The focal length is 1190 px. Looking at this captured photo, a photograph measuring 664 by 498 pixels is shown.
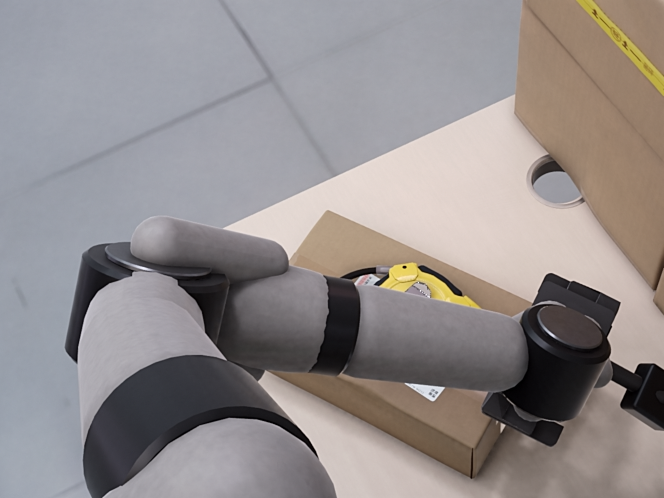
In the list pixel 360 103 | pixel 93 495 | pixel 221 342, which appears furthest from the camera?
pixel 360 103

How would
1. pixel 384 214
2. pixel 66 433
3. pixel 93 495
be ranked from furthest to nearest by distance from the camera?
pixel 66 433 > pixel 384 214 > pixel 93 495

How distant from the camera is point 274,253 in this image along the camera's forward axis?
29.00 inches

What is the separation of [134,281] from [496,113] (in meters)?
0.71

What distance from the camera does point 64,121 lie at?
2.29m

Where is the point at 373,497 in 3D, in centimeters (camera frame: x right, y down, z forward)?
(3.7, 22.3, 106.3)

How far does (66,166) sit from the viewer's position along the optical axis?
2232 millimetres

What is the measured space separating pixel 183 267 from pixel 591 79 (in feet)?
1.73

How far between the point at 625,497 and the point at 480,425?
15.0 centimetres

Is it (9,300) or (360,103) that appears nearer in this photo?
(9,300)

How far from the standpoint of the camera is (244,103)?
227.6 cm

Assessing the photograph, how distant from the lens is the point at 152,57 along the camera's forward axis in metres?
2.36

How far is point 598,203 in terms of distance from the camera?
46.35 inches

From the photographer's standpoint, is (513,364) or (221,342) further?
(513,364)

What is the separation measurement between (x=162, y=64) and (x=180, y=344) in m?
1.88

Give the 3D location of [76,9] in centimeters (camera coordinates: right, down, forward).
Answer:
(-52.8, -49.4, 244.8)

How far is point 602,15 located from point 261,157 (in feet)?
4.14

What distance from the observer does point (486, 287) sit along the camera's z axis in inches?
42.79

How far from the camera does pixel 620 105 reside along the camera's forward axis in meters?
1.03

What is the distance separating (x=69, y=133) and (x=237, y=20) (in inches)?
16.14

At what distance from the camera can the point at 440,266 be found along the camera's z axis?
43.43 inches

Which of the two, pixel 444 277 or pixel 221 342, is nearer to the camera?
pixel 221 342

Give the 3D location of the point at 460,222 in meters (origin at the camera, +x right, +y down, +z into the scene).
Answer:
(0.132, -0.027, 1.210)
